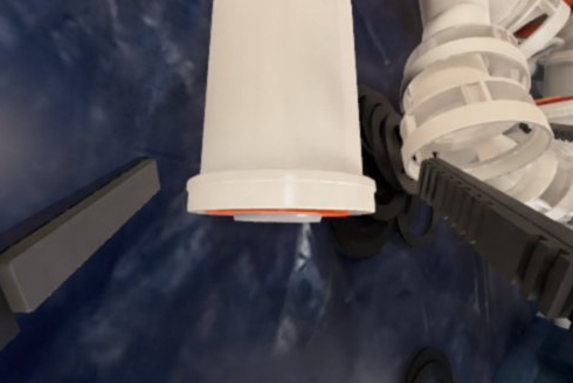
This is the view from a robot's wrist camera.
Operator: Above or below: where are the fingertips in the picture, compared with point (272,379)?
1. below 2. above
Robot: 2
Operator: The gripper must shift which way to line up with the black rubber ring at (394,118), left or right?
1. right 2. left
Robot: 1
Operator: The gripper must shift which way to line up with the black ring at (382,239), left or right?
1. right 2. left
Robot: 1
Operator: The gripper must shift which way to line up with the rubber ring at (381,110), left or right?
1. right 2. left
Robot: 1
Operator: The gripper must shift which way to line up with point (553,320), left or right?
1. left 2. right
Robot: 2
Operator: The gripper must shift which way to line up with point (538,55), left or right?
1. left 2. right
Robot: 2
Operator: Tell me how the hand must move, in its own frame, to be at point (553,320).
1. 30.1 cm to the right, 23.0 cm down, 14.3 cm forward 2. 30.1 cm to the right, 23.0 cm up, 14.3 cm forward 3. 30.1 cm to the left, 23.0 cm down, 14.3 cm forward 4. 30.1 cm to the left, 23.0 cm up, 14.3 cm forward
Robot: 1
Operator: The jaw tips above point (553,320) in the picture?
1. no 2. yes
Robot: 2
